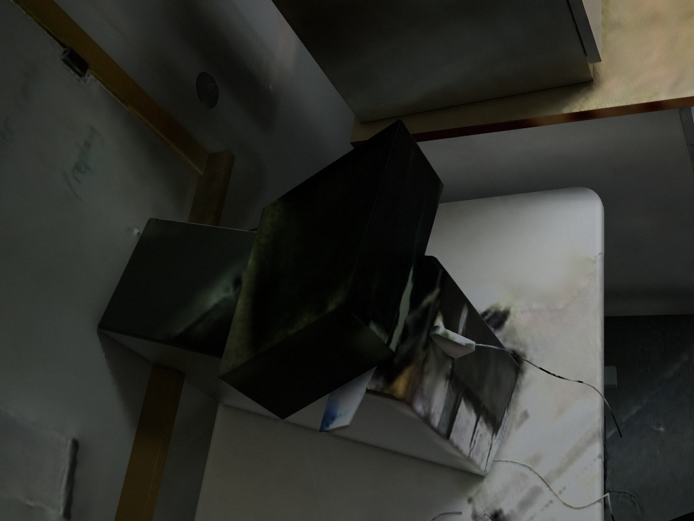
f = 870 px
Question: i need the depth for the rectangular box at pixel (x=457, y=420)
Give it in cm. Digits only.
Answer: 133

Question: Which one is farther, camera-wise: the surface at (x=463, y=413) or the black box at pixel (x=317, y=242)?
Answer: surface at (x=463, y=413)

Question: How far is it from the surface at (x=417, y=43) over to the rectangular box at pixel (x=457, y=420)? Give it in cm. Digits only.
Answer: 64

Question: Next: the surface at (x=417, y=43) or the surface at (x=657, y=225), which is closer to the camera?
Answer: surface at (x=417, y=43)

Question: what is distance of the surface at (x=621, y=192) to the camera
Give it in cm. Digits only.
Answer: 175

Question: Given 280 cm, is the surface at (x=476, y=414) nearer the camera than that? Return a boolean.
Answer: True

